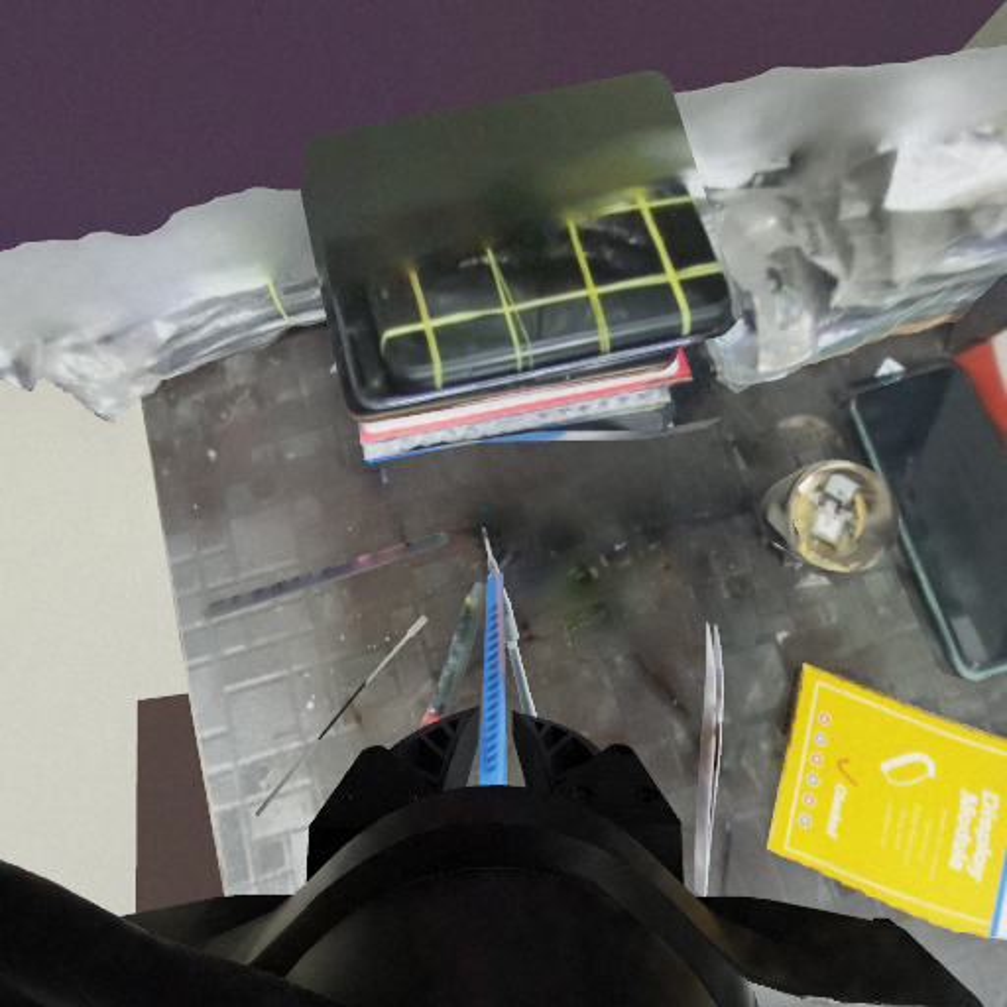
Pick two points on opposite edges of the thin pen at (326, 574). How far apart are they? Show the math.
True size ≈ 13.8 cm
Opposite edges: (203, 613), (447, 537)
Apparent size = √((447 − 203)² + (613 − 537)²) = 256 px
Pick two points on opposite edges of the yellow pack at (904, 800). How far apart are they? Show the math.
True size ≈ 9.7 cm
Opposite edges: (869, 896), (937, 714)
Apparent size = √((937 − 869)² + (896 − 714)²) = 194 px
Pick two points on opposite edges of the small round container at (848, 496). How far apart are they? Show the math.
True size ≈ 5.6 cm
Opposite edges: (829, 460), (829, 569)
Apparent size = 569 − 460 = 109 px
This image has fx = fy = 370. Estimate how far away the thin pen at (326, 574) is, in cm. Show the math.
Depth = focal length × true size ÷ apparent size = 370 × 13.8 ÷ 256 = 19.9 cm
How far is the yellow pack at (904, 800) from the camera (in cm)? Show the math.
Depth = focal length × true size ÷ apparent size = 370 × 9.7 ÷ 194 = 18.5 cm
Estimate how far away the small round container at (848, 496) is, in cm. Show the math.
Depth = focal length × true size ÷ apparent size = 370 × 5.6 ÷ 109 = 19.0 cm
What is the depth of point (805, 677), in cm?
19.7
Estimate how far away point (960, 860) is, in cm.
18.0
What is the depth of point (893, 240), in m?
0.164
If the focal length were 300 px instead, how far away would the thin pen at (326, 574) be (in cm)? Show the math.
Depth = focal length × true size ÷ apparent size = 300 × 13.8 ÷ 256 = 16.2 cm
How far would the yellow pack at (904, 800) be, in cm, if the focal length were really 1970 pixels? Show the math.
Depth = focal length × true size ÷ apparent size = 1970 × 9.7 ÷ 194 = 98.5 cm
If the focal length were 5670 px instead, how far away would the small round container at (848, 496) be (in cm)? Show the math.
Depth = focal length × true size ÷ apparent size = 5670 × 5.6 ÷ 109 = 291.3 cm
